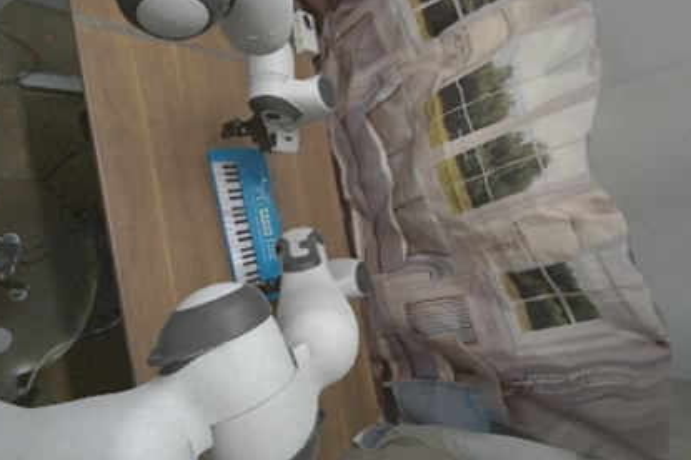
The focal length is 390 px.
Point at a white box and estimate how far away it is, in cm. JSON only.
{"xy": [300, 39], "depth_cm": 133.0}
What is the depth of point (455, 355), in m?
1.132
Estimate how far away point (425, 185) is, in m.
1.126
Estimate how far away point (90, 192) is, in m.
1.590
